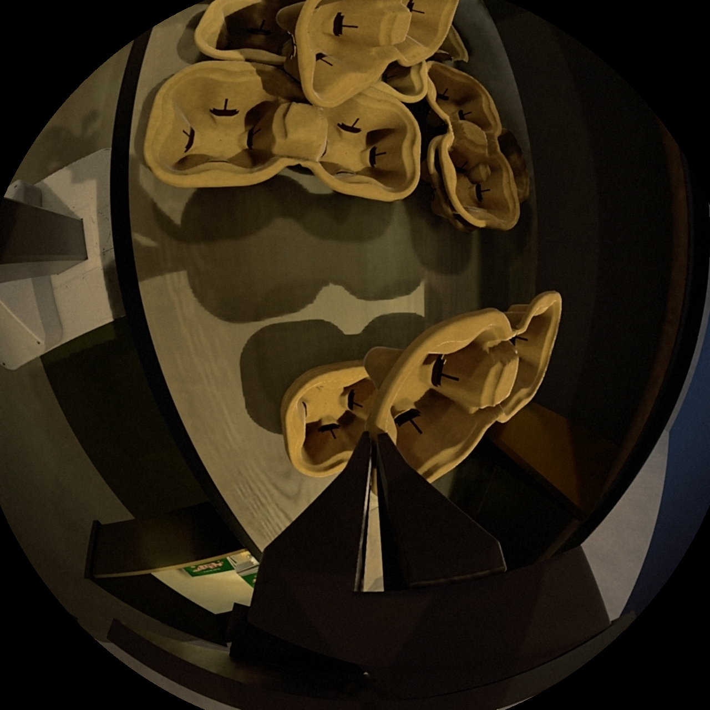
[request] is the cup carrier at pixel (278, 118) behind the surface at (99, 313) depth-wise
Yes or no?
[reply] No
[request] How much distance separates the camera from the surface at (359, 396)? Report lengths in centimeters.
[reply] 25.7 centimeters
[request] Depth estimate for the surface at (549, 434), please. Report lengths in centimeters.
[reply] 39.9 centimeters
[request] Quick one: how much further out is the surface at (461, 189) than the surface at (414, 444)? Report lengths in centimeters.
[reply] 8.9 centimeters
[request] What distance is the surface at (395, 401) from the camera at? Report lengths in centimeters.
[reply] 16.8 centimeters
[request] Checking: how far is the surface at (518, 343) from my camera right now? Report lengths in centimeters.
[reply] 21.9 centimeters
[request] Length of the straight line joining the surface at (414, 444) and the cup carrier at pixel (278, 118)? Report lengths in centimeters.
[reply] 23.9 centimeters
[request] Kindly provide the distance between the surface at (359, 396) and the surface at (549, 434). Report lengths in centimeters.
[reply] 41.1 centimeters
